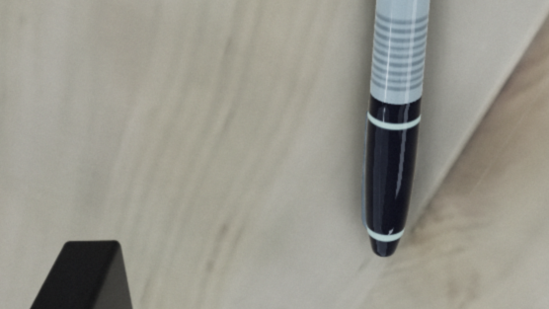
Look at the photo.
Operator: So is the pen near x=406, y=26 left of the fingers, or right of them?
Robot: right
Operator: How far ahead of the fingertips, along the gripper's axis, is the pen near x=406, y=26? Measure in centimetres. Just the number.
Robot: 6.0
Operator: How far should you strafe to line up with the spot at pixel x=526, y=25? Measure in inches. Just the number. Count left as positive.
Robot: -1.5
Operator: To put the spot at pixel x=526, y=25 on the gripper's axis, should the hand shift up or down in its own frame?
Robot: up
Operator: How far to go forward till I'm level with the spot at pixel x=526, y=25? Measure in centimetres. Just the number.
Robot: 7.1
